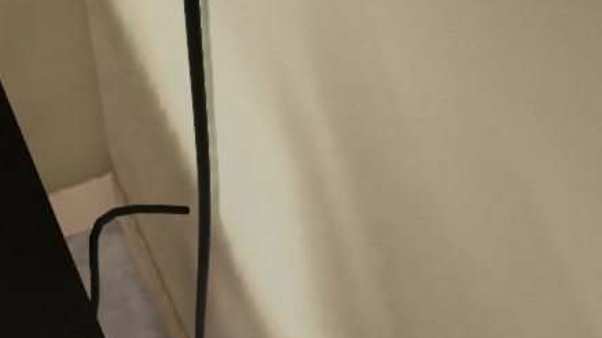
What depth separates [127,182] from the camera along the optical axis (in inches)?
60.03

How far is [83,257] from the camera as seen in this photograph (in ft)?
5.686

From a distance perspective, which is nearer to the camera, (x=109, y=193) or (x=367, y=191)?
(x=367, y=191)

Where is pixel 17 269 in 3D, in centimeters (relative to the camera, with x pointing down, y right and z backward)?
(6.9, -19.4, -88.4)

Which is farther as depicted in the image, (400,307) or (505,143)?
(400,307)

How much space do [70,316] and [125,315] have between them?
840mm

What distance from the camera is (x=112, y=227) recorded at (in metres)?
1.754

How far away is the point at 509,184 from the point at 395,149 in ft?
0.346

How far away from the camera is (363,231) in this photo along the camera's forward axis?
0.631 m

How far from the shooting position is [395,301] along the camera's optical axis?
0.625 meters

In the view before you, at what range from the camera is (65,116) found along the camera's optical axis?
1.457m

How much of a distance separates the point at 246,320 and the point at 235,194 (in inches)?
7.72

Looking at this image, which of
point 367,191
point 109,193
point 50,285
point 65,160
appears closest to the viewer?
point 367,191

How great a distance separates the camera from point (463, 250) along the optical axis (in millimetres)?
505

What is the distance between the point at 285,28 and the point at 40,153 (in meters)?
0.933

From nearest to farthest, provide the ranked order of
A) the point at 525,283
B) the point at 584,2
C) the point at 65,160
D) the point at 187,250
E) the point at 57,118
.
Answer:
the point at 584,2 < the point at 525,283 < the point at 187,250 < the point at 57,118 < the point at 65,160

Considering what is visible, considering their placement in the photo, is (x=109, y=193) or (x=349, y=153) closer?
(x=349, y=153)

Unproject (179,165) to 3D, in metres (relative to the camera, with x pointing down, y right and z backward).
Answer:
(-0.003, -0.103, -1.101)

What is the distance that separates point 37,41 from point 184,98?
39.5cm

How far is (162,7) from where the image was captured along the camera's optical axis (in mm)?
903

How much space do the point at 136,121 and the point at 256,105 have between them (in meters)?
0.521

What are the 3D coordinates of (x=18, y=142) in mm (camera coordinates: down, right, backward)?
(-19, -202, -924)

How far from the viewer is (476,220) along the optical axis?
1.576 ft
